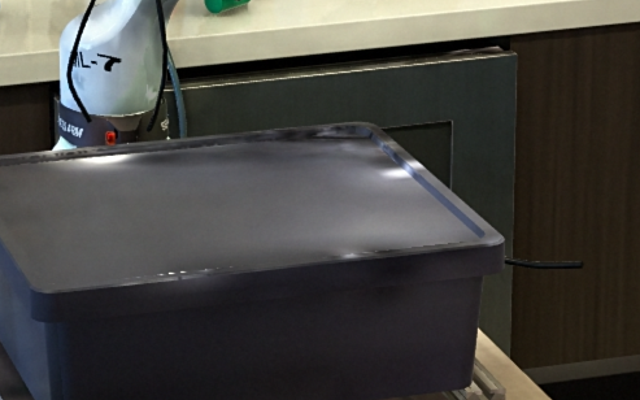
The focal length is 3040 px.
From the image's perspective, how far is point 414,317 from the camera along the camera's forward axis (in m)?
2.840

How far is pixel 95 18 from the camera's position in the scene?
323.8cm

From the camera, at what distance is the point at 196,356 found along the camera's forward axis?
2785 mm

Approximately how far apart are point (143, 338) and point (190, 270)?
7.5 centimetres

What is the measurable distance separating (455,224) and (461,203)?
4.3 centimetres

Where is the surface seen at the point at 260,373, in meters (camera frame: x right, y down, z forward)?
(-0.055, 0.160, 2.811)

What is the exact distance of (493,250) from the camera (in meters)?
2.826

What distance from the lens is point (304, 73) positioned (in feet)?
12.463

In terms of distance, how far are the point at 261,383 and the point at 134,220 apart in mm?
218

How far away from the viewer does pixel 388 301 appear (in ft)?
9.269

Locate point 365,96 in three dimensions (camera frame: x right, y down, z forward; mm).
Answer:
(57, -130, 3826)

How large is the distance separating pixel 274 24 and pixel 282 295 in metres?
1.090

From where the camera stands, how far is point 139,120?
3247mm

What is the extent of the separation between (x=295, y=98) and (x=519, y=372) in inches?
33.29

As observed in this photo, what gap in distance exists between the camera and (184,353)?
9.121 ft

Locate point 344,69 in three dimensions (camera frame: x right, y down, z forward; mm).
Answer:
(31, -164, 3815)

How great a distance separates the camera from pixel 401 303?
2830 millimetres
